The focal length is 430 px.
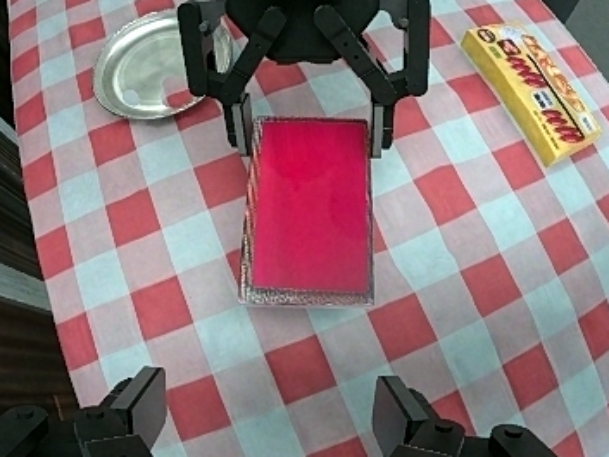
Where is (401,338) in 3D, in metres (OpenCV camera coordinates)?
(0.071, 0.079, 0.302)

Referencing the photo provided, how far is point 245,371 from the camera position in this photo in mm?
294

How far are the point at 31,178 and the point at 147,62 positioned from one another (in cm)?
15.7

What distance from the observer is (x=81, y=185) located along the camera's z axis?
34.1cm

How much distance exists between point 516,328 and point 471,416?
7.5 cm

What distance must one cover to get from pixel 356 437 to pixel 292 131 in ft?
0.703

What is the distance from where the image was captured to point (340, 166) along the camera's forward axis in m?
0.271

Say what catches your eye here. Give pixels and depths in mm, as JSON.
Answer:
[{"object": "silver plate", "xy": [125, 59], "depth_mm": 385}, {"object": "yellow food box", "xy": [546, 128], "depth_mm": 340}]

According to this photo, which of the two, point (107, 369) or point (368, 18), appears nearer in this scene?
point (368, 18)

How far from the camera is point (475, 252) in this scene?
1.064 ft

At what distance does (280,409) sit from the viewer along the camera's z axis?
28.5cm

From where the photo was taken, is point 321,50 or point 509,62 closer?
point 321,50

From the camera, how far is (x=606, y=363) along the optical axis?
0.293 meters

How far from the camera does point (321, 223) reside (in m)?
0.259

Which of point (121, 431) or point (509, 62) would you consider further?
point (509, 62)

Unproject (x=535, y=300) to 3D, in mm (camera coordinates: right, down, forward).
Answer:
(184, 55, 308)

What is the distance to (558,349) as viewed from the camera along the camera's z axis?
0.973 ft

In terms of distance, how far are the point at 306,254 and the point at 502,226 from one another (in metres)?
0.181
